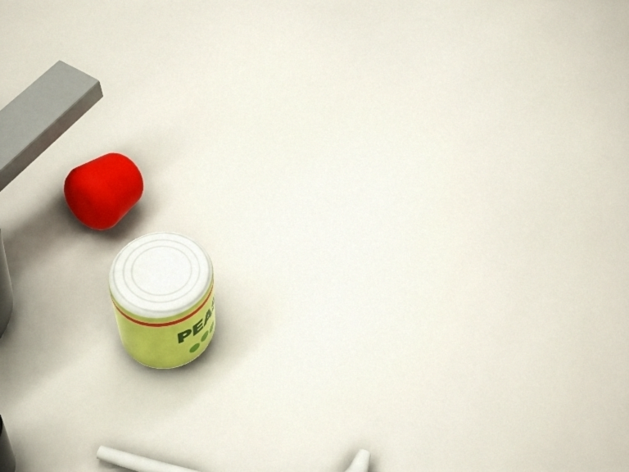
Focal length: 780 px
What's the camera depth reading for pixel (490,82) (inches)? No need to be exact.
Roughly 20 in.

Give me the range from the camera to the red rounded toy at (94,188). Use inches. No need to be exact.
Roughly 15 in.

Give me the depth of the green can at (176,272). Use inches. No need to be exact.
Roughly 13 in.

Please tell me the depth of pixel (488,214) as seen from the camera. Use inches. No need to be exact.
Roughly 17 in.

